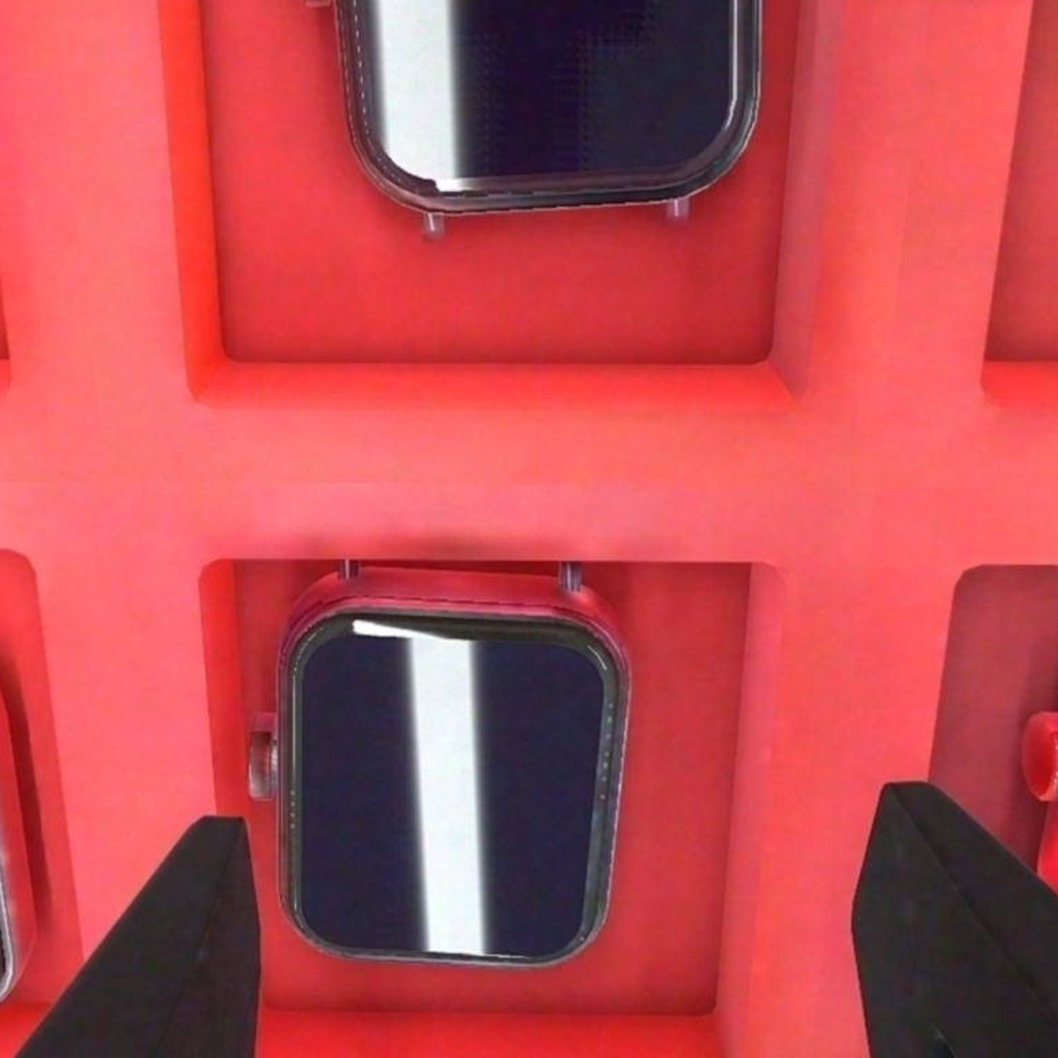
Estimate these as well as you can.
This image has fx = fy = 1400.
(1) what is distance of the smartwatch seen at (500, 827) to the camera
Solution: The smartwatch seen at (500, 827) sits 14.4 centimeters from the camera.
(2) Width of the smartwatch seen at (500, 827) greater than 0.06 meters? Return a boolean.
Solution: false
